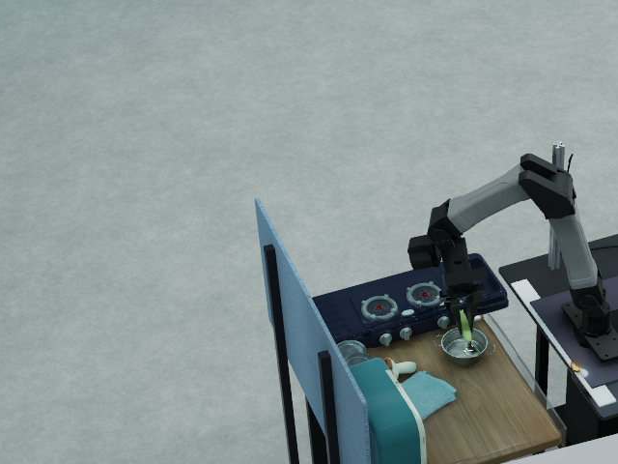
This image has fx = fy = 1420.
Question: Guess how far point (613,159) is from the lens.
[A] 4.77m
[B] 2.53m
Answer: A

Question: Estimate depth: point (455,168).
[A] 1.56m
[B] 4.80m
[C] 8.40m
[D] 2.74m
Answer: B

Question: What distance is point (154,277) from the camera at?
[A] 2.53m
[B] 4.45m
Answer: B

Question: Point (509,172) — depth?
[A] 1.51m
[B] 0.79m
[C] 5.52m
[D] 2.89m
Answer: D

Question: Tell which is farther away: point (599,182) or point (562,218).
[A] point (599,182)
[B] point (562,218)
Answer: A

Question: Point (497,147) is how far from the camera?
[A] 12.35m
[B] 7.76m
[C] 19.66m
[D] 4.88m
Answer: D

